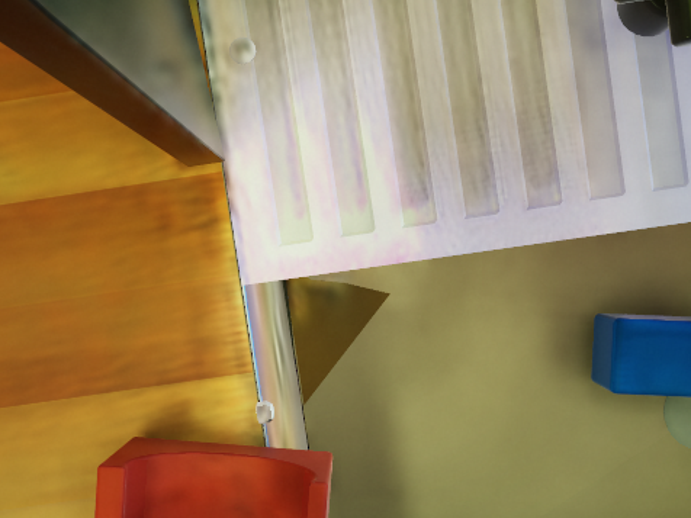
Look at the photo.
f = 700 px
Estimate how far pixel [92, 465] lies from pixel [63, 399] in the physical scene. ~2.1 centimetres
Find the distance between the red arch located at [208, 481] and pixel [341, 451]. ~11.1 centimetres
Is pixel [82, 334] less than 29 centimetres out from the lens? (Y/N) Y
Tell me how far into the scene the red arch located at [208, 481] sits, measured from the camera. ~19.6 centimetres
please estimate depth for pixel [154, 302] ~20.8 centimetres
